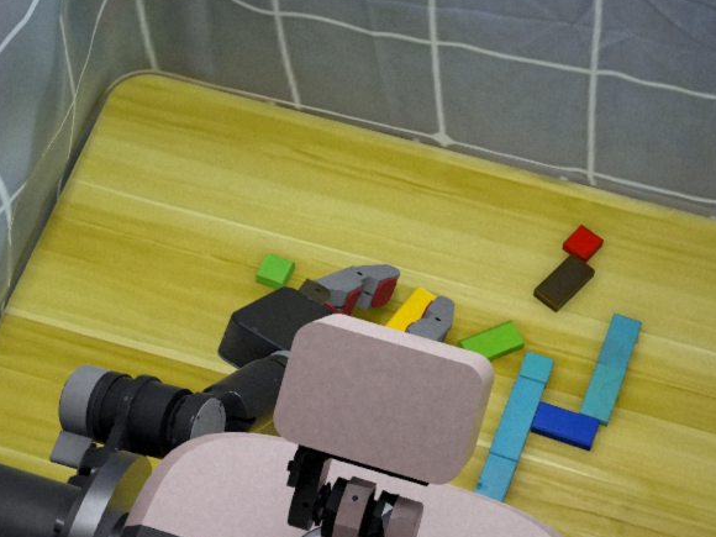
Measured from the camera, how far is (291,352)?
1.152m

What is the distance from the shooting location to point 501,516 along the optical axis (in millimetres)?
1305

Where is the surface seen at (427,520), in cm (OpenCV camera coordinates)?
(4.3, 15.6, 130.3)

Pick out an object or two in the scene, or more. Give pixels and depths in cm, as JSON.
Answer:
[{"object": "long green block", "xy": [493, 338], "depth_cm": 202.3}, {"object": "dark brown block", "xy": [573, 266], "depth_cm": 206.9}, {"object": "small red cube", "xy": [583, 236], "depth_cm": 208.8}, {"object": "long light blue block", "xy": [515, 440], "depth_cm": 196.5}, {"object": "dark blue flat block", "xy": [577, 426], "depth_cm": 197.4}]

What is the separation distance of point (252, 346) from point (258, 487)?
0.490 meters

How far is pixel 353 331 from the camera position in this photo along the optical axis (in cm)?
114.7

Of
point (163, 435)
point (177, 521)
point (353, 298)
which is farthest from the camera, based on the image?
point (353, 298)

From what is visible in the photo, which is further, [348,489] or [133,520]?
[133,520]

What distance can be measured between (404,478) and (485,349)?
866 mm

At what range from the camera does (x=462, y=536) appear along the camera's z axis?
129.7 cm

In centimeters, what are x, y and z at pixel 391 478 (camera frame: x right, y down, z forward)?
(2.1, 13.2, 131.8)

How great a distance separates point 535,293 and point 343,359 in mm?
927

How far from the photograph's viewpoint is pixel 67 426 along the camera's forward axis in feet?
5.497

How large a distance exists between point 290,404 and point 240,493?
172mm

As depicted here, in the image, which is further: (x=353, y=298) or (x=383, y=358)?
(x=353, y=298)

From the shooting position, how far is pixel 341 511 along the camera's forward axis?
1167mm

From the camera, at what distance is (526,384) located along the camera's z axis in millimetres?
1997

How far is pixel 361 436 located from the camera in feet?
3.767
